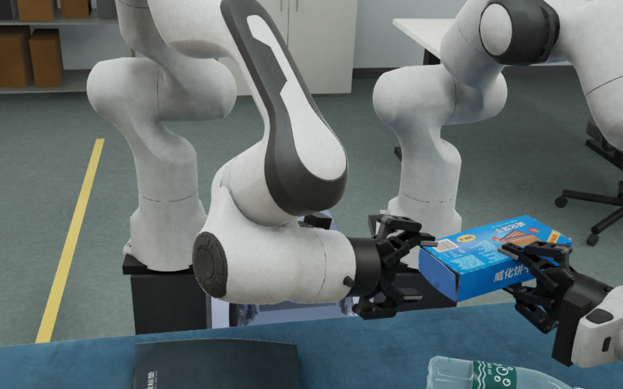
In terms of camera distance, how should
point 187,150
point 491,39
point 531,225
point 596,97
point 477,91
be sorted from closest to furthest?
1. point 596,97
2. point 491,39
3. point 531,225
4. point 477,91
5. point 187,150

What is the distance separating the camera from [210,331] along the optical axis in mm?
1133

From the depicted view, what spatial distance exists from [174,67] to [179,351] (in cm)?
45.1

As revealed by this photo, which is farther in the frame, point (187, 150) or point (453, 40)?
point (187, 150)

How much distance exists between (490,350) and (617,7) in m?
0.59

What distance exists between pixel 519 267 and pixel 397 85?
1.230 feet

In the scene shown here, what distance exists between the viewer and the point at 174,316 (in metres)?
1.32

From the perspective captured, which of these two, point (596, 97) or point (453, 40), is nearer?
point (596, 97)

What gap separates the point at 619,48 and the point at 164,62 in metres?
0.67

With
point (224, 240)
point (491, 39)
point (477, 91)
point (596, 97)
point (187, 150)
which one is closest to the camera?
point (224, 240)

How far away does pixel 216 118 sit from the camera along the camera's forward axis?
117.9 cm

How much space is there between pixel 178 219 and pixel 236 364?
32.9 centimetres

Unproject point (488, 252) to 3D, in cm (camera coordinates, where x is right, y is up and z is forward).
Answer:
(25.8, -8.5, 97.6)

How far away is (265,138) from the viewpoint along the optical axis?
70.1cm

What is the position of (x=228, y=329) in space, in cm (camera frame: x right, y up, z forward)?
(-14.0, -22.9, 113.8)

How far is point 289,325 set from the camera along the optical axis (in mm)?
1155

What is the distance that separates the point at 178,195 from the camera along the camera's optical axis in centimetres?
122.0

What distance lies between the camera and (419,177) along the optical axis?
4.086ft

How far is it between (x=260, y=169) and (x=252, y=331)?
0.51m

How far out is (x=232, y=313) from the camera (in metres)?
1.33

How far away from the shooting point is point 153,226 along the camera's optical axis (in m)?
1.24

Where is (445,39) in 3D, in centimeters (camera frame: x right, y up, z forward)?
(21.7, 25.2, 108.5)

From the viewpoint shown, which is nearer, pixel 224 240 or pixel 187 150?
pixel 224 240
